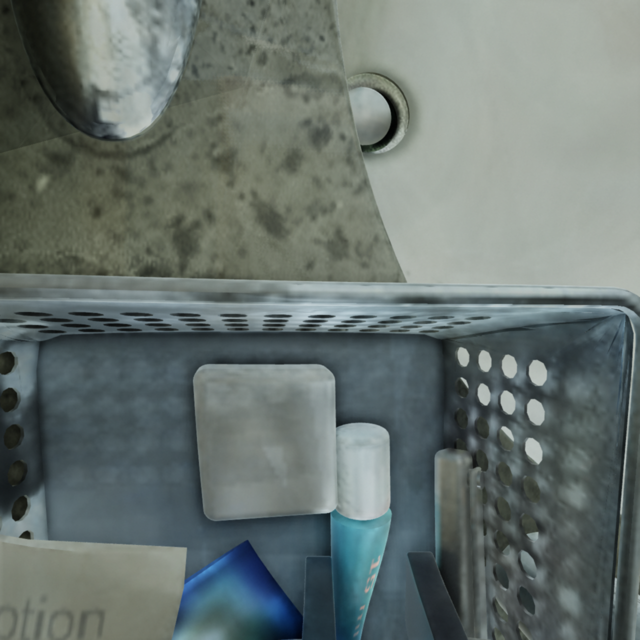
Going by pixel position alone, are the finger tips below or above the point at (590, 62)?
Below
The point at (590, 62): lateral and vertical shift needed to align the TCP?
Right by 17.5 centimetres and up by 24.4 centimetres
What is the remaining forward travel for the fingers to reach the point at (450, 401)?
~2.2 centimetres
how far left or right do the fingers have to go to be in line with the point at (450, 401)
Right by 2.9 centimetres
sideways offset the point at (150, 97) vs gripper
Left by 6.3 centimetres
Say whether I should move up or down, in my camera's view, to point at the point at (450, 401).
Up
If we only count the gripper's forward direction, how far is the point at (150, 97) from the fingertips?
~1.0 centimetres
